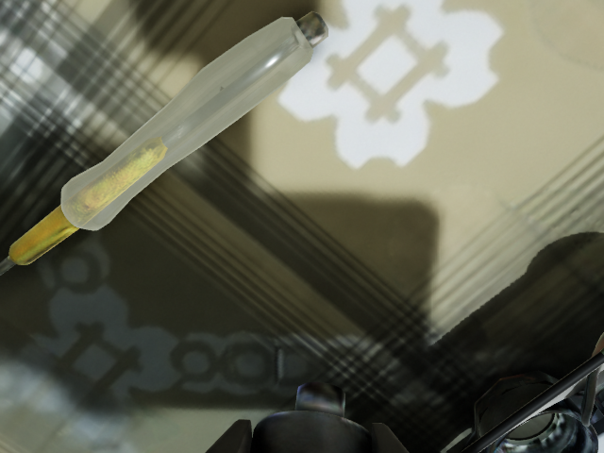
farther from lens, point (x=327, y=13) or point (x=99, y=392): point (x=99, y=392)
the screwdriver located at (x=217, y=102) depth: 120 mm
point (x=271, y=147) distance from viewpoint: 137 mm
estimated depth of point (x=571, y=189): 137 mm
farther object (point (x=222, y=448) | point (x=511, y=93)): point (x=511, y=93)
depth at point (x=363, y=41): 127 mm
